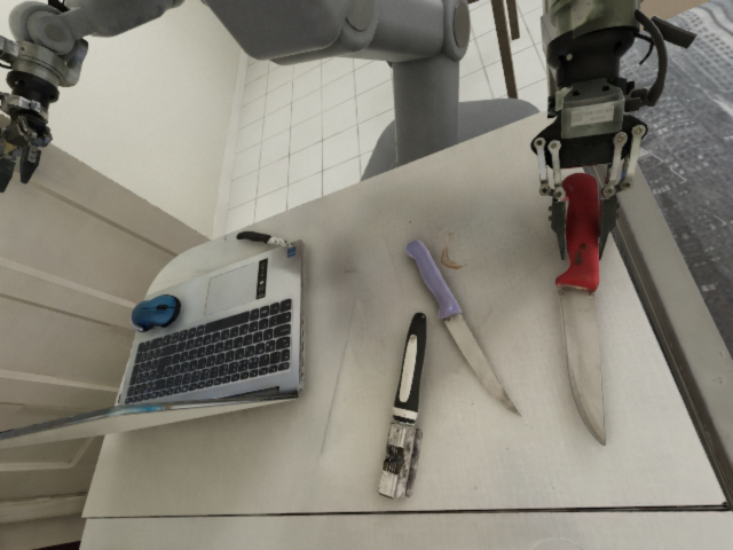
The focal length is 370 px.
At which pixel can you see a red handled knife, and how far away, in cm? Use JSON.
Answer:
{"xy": [583, 370], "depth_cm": 33.1}

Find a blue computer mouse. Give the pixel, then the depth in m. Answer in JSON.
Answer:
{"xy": [160, 306], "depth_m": 0.632}

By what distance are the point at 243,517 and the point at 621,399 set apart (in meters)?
0.435

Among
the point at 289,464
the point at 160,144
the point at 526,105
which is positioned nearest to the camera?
the point at 289,464

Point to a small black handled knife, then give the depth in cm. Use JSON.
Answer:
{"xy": [253, 235], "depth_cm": 64.2}

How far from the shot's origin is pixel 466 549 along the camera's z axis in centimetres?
33.9

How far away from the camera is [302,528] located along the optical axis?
413 millimetres

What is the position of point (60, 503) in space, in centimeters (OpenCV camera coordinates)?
(-87.0, 64.9, 105.8)

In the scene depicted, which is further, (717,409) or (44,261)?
(44,261)

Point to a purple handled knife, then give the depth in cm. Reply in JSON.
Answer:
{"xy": [431, 277], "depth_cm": 44.8}

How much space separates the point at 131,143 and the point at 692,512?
195.9 centimetres

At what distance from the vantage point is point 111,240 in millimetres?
921

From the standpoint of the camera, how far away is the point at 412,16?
756mm

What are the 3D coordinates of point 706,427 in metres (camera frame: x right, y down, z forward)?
(0.299, 0.135, 0.328)

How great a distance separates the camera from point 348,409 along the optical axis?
0.446 m

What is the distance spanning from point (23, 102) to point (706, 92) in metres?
1.043

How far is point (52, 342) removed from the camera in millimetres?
911

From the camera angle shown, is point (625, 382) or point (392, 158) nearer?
point (625, 382)

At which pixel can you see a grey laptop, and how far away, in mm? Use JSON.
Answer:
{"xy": [244, 321], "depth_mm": 563}

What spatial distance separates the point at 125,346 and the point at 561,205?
1142 millimetres

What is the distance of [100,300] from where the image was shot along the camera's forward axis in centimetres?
94.5

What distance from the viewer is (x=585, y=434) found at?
0.334 metres
